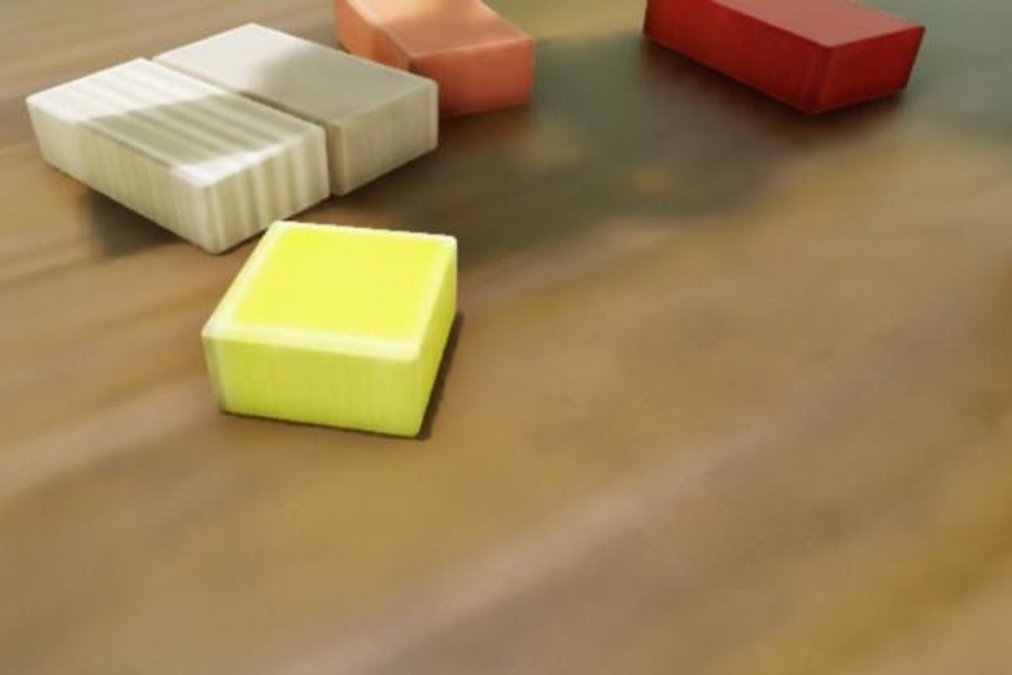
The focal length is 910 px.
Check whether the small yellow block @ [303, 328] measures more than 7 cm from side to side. no
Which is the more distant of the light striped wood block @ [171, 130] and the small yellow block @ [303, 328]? My answer is the light striped wood block.
